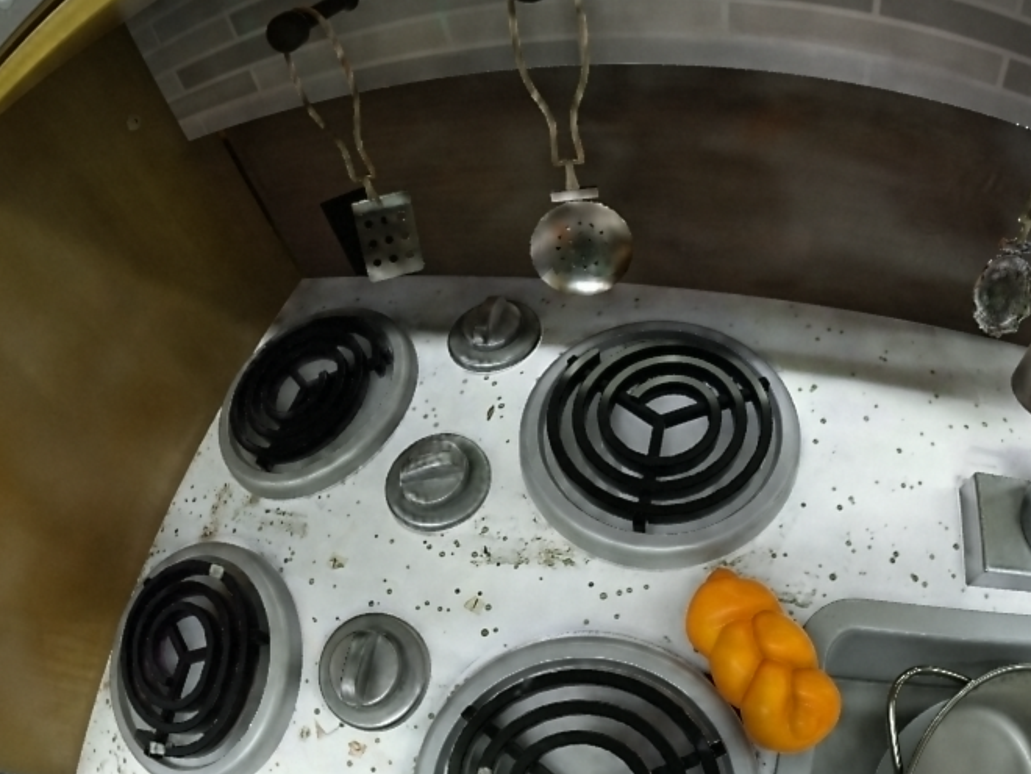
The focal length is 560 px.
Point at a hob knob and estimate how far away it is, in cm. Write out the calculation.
Location: (424, 480)
Endpoints: (399, 473), (468, 473)
Size in the image = 468 - 399 = 69 px
Physical size ~ 3.2 cm
Distance from the camera = focal length * physical size / size in the image = 560 * 3.2 / 69 = 26.0 cm
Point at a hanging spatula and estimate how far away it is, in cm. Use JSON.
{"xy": [386, 269], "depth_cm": 25.4}
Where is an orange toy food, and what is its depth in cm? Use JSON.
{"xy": [749, 652], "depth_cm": 18.6}
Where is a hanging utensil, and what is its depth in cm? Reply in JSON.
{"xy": [550, 229], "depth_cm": 22.5}
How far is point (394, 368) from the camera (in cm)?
29.7
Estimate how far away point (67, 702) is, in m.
0.204
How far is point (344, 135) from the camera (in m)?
0.260
